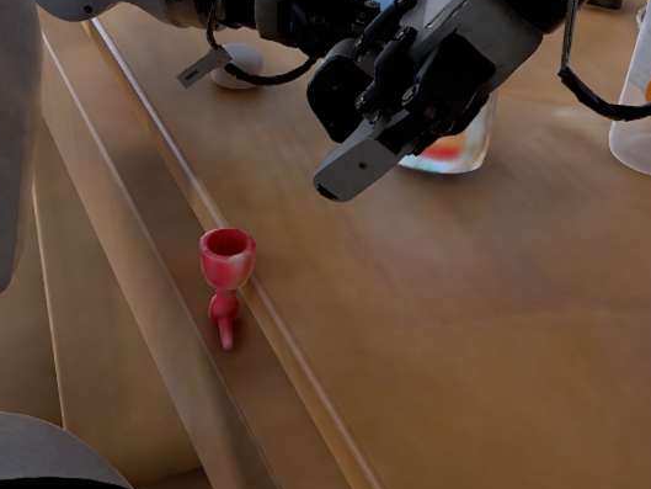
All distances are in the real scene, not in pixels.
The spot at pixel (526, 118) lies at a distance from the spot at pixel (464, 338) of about 231 mm.
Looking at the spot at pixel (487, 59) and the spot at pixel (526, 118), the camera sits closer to the spot at pixel (487, 59).
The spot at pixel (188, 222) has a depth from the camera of 600 mm.
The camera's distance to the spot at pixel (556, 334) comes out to 495 mm.
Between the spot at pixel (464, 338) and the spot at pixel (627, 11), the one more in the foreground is the spot at pixel (464, 338).
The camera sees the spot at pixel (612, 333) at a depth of 498 mm.
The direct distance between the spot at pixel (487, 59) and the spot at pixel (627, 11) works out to 454 mm.
